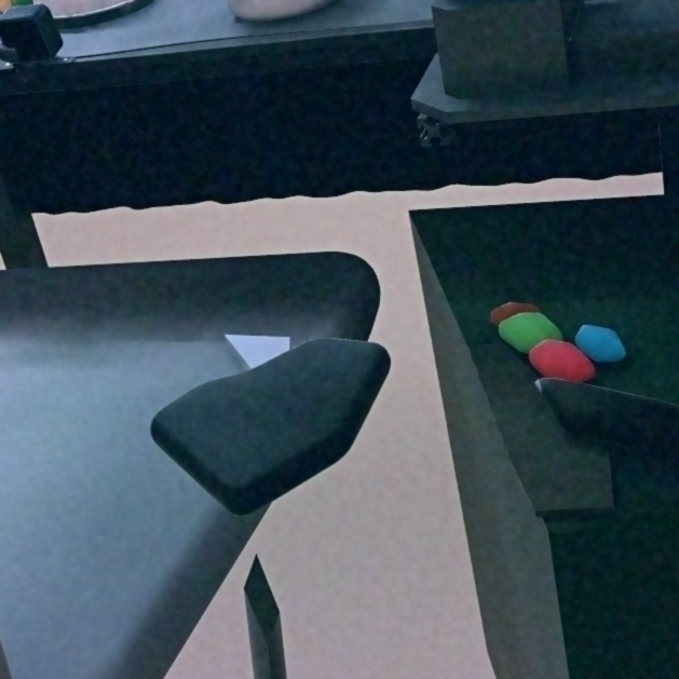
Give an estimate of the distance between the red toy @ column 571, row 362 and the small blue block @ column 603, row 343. 0.04 m
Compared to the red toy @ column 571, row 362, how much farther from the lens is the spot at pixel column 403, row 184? The spot at pixel column 403, row 184 is 1.13 m farther back.
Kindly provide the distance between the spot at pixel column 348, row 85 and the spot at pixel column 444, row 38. ~1.18 m
